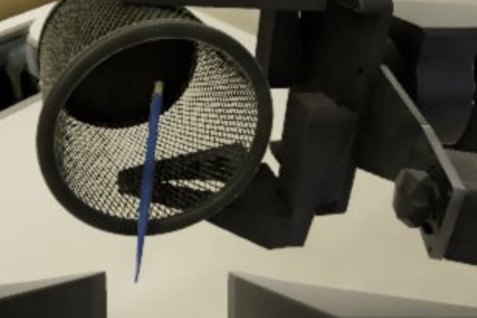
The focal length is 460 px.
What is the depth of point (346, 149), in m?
0.194
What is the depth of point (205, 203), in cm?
18.6
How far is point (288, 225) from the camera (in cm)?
20.3
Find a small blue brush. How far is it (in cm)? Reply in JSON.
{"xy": [150, 159], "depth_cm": 20.6}
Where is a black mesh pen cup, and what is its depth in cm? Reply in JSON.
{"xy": [130, 41], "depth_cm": 14.5}
